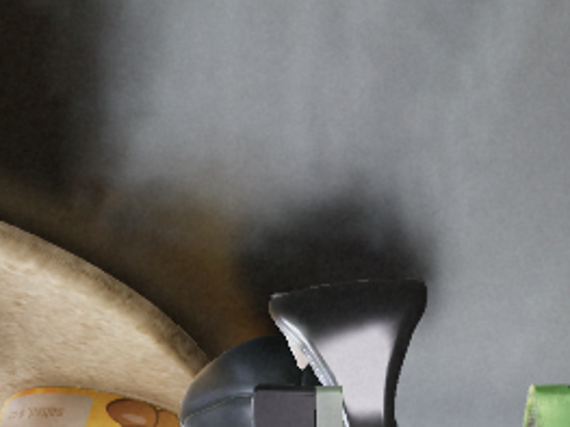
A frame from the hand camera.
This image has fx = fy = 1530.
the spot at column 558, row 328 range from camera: 0.37 metres.
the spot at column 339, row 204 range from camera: 0.34 metres.
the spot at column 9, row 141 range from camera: 0.35 metres.
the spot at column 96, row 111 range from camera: 0.33 metres.
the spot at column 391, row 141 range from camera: 0.31 metres.
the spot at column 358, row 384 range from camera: 0.19 metres.
